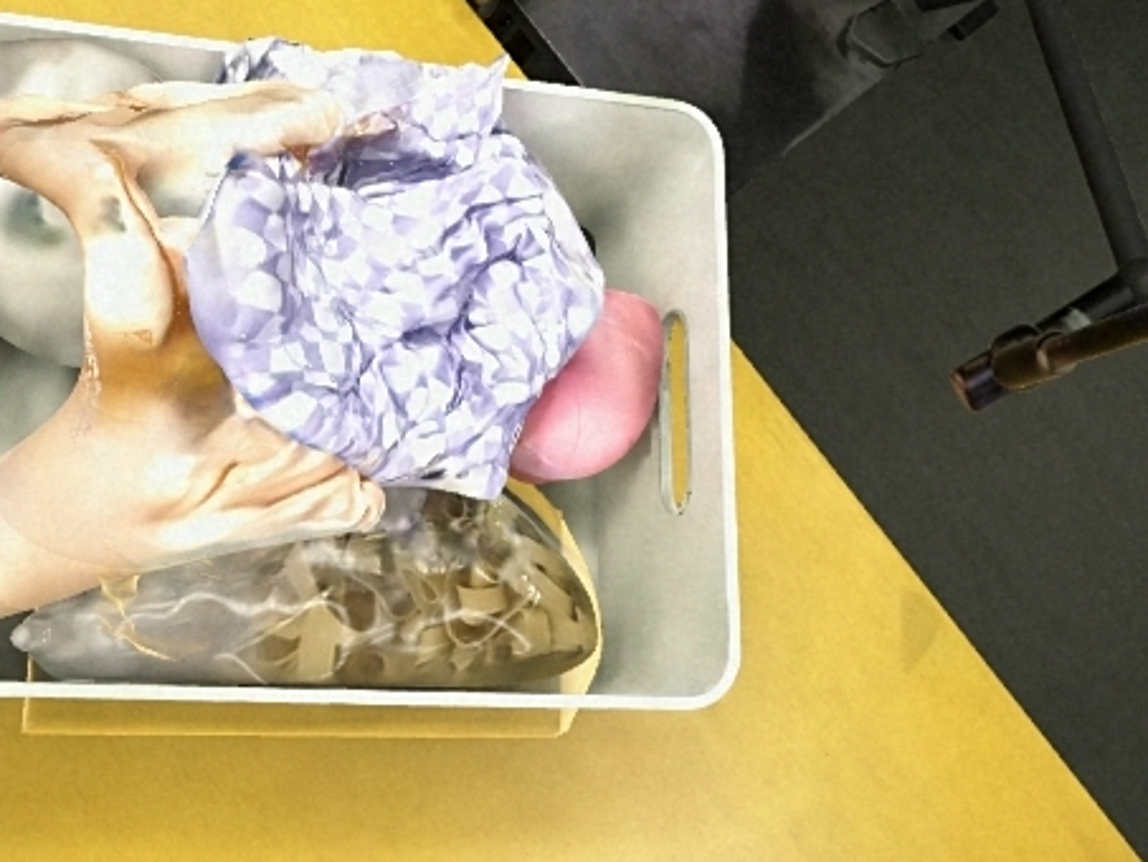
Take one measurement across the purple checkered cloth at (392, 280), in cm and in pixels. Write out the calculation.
Physical size ≈ 19.9 cm
Endpoints: (367, 475), (421, 63)
Size in pixels = √((421 - 367)² + (475 - 63)²) = 416 px
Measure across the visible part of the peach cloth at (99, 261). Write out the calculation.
Physical size ≈ 18.3 cm
Endpoints: (82, 101), (131, 559)
Size in pixels = √((131 - 82)² + (559 - 101)²) = 461 px
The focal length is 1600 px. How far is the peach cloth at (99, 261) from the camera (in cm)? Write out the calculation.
Depth = focal length · physical size / size in pixels = 1600 · 18.3 / 461 = 63.5 cm
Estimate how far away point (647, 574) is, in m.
0.812
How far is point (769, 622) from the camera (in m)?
0.901
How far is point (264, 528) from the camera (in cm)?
65.8
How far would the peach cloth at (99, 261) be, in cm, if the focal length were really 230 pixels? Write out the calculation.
Depth = focal length · physical size / size in pixels = 230 · 18.3 / 461 = 9.1 cm
